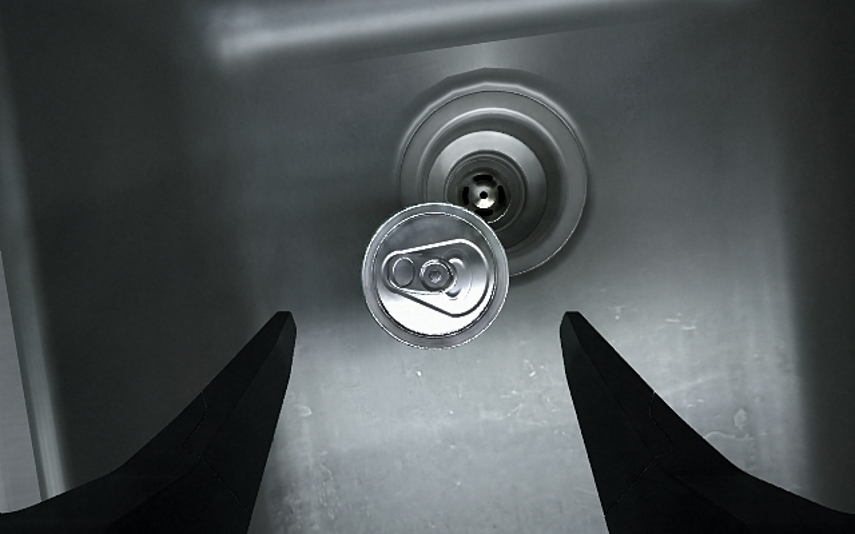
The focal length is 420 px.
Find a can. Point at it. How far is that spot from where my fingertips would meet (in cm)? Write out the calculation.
Where the fingertips would meet: at (428, 321), depth ≈ 13.7 cm
Can: at (428, 302), depth ≈ 15.3 cm
Ahead = object depth - fingertip depth = 15.3 - 13.7 = 1.6 cm
Right of the fingertips ≈ 0.0 cm
Down from the fingertips ≈ -0.5 cm
Total distance = sqrt(ahead^2 + right^2 + down^2) = sqrt(1.6^2 + 0.0^2 + (-0.5)^2) = 1.7 cm
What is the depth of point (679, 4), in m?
0.244
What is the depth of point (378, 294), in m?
0.154
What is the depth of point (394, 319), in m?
0.155
